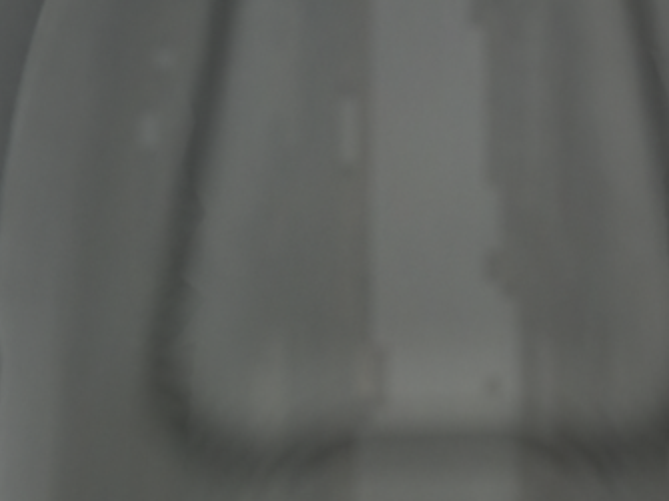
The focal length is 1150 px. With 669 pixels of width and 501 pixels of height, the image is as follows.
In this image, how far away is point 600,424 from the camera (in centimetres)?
3.8

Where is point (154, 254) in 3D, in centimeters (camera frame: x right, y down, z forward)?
(-0.7, 0.0, 4.6)

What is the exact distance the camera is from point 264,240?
0.141 feet

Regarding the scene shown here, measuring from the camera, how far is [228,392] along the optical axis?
0.041 m

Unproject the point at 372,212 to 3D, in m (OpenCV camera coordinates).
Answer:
(0.001, -0.001, 0.041)

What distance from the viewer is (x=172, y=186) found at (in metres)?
0.047

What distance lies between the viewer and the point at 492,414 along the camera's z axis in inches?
1.47

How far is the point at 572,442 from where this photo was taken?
3.7cm

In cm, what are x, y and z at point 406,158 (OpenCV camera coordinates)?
(0.3, -0.3, 4.2)

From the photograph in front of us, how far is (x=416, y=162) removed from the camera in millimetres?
42

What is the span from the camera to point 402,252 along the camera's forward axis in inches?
1.59

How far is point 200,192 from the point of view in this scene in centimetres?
4.6

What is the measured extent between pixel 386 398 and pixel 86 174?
2.1cm
